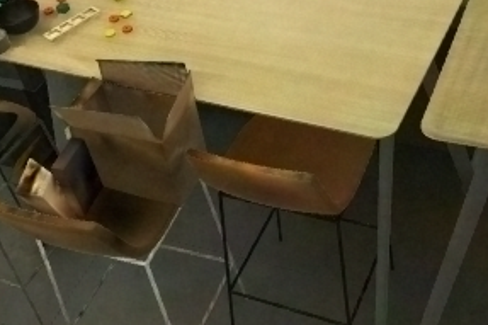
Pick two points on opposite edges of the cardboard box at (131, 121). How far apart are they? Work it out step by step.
Physical span ~ 41.8 cm
Opposite edges: (70, 106), (203, 140)
Apparent span = sqrt((203 - 70)**2 + (140 - 106)**2) = 137 px
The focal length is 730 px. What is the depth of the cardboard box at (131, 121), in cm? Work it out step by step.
Depth = focal length * physical span / apparent span = 730 * 41.8 / 137 = 222.7 cm
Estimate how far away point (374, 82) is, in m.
2.077
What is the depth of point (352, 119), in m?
1.980
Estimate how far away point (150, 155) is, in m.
2.086
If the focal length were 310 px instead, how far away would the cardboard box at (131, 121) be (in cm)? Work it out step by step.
Depth = focal length * physical span / apparent span = 310 * 41.8 / 137 = 94.6 cm
